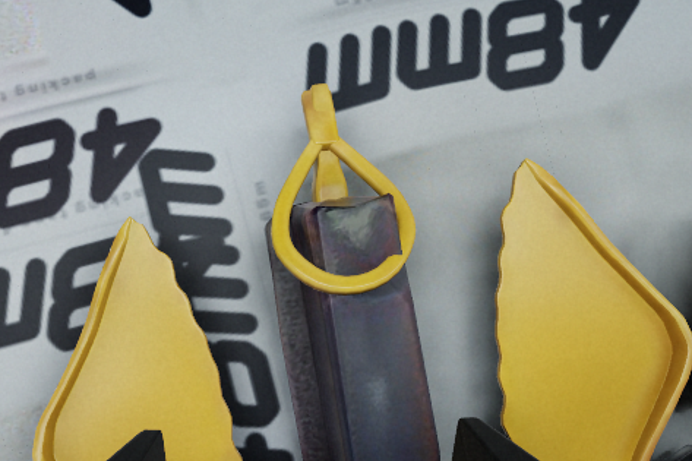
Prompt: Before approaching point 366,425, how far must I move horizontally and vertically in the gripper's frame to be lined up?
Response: right by 0.014 m; down by 0.022 m

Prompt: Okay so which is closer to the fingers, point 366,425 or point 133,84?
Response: point 366,425

